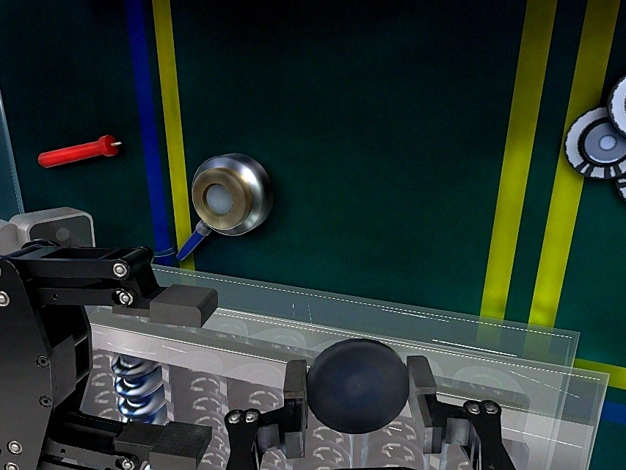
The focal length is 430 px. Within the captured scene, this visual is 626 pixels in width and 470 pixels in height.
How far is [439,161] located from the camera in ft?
0.906

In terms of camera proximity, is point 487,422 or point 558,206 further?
point 558,206

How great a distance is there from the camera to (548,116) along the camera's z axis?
0.248 m

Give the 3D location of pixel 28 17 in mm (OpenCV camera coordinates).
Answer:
(-228, -174, 355)

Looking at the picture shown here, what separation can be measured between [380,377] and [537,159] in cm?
17.2

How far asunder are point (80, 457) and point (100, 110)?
0.908 feet

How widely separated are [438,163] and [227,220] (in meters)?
0.149

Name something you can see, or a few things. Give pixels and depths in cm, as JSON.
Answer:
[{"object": "metallic cylinder", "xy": [235, 194], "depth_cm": 29.9}, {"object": "shiny blue-silver disc", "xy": [137, 366], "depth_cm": 32.4}]

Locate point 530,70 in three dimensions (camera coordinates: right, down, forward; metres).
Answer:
(0.124, -0.094, 0.245)

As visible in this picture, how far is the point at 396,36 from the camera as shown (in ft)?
0.868

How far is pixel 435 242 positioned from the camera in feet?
0.958

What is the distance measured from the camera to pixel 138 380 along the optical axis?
0.329 m

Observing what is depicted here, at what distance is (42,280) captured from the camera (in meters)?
0.155

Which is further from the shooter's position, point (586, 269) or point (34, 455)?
point (586, 269)

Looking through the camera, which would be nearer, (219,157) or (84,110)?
(219,157)

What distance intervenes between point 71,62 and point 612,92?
0.379 meters

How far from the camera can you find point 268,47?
0.964 feet

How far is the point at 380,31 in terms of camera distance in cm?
26.7
